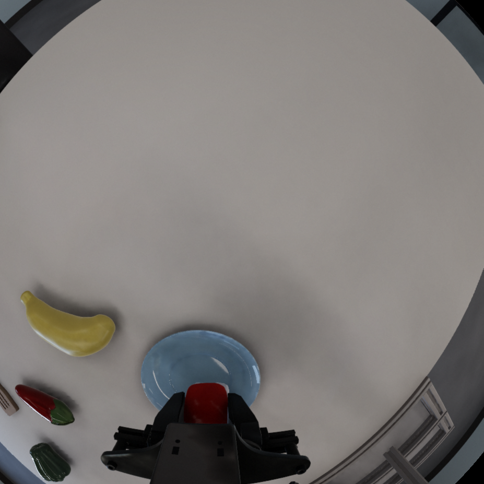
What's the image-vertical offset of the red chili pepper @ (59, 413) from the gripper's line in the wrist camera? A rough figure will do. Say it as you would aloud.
Down by two inches
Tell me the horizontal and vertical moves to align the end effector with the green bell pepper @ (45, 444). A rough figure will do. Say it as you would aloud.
Left by eight inches; down by five inches
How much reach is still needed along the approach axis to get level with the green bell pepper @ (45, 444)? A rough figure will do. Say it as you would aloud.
One inch
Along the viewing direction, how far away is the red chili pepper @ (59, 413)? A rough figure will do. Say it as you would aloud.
Six inches
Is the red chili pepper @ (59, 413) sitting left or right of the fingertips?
Left
